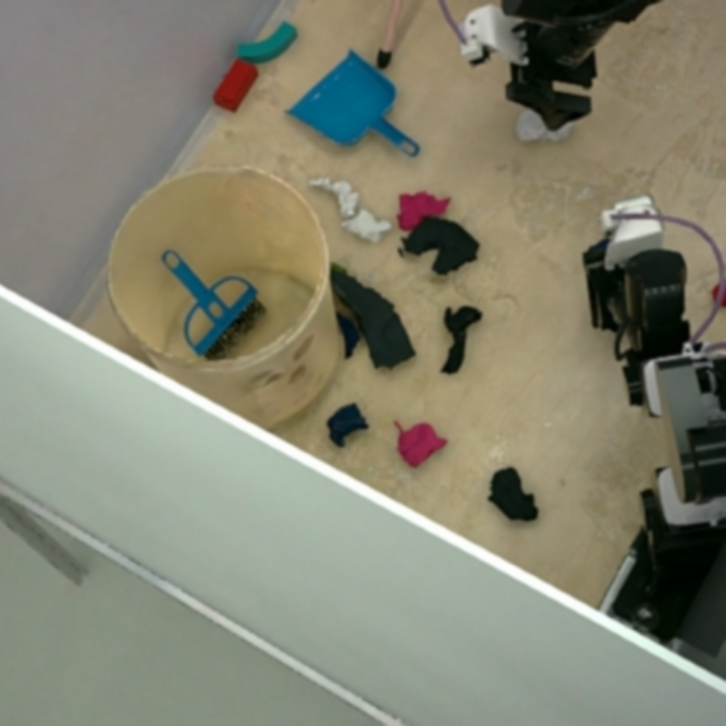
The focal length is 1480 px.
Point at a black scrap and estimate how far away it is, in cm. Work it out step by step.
Position in the image: (451, 253)
Edges: (411, 231), (474, 261)
Size in pixels = √((474 - 411)² + (261 - 231)²) = 70 px
True size ≈ 8.4 cm
Depth = focal length · true size / size in pixels = 1480 · 8.4 / 70 = 177.6 cm
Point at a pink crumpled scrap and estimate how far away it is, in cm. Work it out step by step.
Position in the image: (418, 207)
Edges: (397, 213), (447, 206)
Size in pixels = √((447 - 397)² + (213 - 206)²) = 50 px
True size ≈ 5.9 cm
Depth = focal length · true size / size in pixels = 1480 · 5.9 / 50 = 174.6 cm
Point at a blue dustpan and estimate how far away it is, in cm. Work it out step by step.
Position in the image: (347, 85)
Edges: (340, 146), (392, 81)
Size in pixels = √((392 - 340)² + (146 - 81)²) = 83 px
True size ≈ 10.7 cm
Depth = focal length · true size / size in pixels = 1480 · 10.7 / 83 = 190.8 cm
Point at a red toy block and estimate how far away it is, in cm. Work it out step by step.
Position in the image: (232, 91)
Edges: (222, 107), (249, 63)
Size in pixels = √((249 - 222)² + (107 - 63)²) = 52 px
True size ≈ 6.5 cm
Depth = focal length · true size / size in pixels = 1480 · 6.5 / 52 = 185.0 cm
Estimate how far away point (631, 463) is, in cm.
164.0
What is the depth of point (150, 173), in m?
1.881
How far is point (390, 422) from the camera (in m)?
1.705
